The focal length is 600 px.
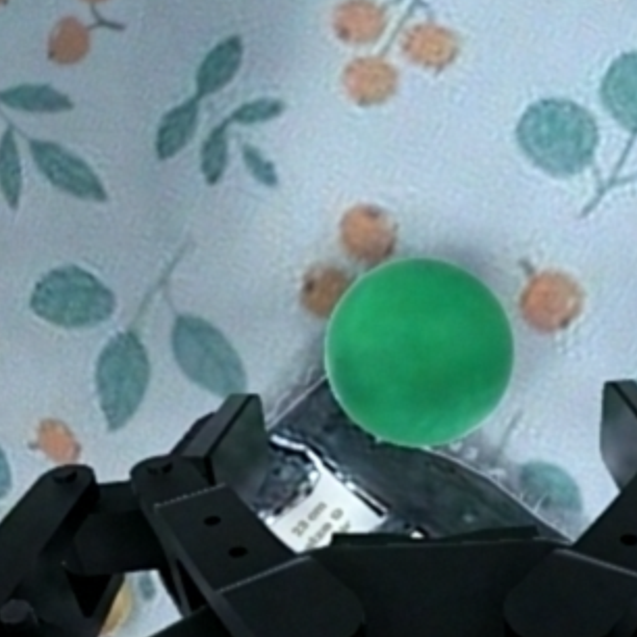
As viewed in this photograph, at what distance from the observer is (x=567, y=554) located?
0.201 ft

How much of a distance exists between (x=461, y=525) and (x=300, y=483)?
0.203 feet

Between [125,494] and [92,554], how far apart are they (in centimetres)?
1.4

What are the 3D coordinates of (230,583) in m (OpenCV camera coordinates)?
(-0.012, 0.032, 0.067)

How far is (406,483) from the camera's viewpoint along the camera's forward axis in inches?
8.37

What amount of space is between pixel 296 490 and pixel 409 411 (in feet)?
0.249

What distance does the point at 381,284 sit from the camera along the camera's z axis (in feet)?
0.573

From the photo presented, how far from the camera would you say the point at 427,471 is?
21.2 centimetres

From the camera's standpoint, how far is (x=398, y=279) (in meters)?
0.173

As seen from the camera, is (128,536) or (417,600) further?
(128,536)

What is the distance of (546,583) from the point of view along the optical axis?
0.186 ft

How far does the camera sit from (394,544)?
0.270 ft

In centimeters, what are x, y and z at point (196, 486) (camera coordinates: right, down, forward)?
(-2.2, 2.9, 10.1)

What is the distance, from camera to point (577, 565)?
5.9cm

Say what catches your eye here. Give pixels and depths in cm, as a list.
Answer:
- green ball (421, 375): 16.2 cm

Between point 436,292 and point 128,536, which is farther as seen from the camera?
point 436,292

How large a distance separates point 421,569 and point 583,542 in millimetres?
22
